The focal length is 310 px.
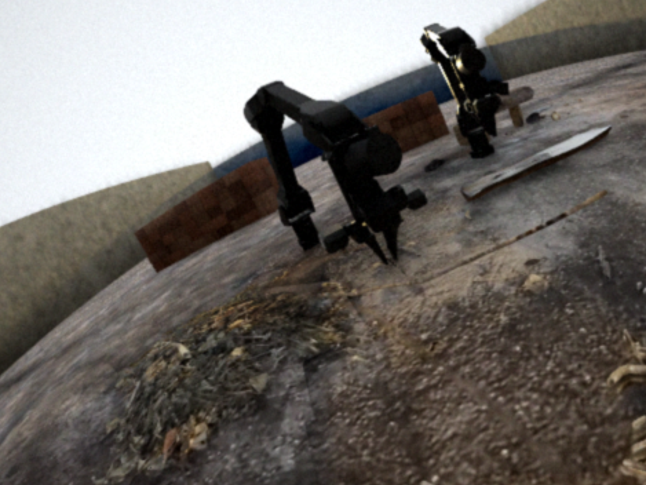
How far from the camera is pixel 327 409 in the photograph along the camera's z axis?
0.939 ft

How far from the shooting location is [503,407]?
195 mm

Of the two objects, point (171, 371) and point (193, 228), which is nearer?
point (171, 371)

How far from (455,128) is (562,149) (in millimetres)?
669

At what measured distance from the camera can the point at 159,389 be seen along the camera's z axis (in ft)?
1.346

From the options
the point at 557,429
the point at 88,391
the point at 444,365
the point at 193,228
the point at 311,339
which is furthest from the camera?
the point at 193,228

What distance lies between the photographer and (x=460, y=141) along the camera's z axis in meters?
1.170

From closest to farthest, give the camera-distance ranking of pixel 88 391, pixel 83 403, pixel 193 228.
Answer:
pixel 83 403
pixel 88 391
pixel 193 228

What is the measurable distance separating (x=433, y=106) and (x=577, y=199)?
1.443 meters

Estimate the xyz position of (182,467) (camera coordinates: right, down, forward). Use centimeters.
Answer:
(-15.6, 25.2, 26.1)

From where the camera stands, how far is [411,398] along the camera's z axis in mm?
253

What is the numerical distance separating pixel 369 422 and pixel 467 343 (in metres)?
0.124

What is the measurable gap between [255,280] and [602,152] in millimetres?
918

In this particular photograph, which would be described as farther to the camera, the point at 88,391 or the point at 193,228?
the point at 193,228

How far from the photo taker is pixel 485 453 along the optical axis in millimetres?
167

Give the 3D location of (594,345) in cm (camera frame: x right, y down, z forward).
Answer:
(23.4, 8.5, 18.7)

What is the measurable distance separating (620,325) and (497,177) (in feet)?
1.509

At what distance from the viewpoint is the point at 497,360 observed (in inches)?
9.47

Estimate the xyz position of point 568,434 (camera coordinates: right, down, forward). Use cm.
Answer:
(17.3, 13.1, 14.1)

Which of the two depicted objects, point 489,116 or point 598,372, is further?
point 489,116

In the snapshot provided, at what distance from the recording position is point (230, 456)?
0.857 feet

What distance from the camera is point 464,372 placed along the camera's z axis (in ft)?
0.818

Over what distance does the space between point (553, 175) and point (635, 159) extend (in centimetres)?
19.9
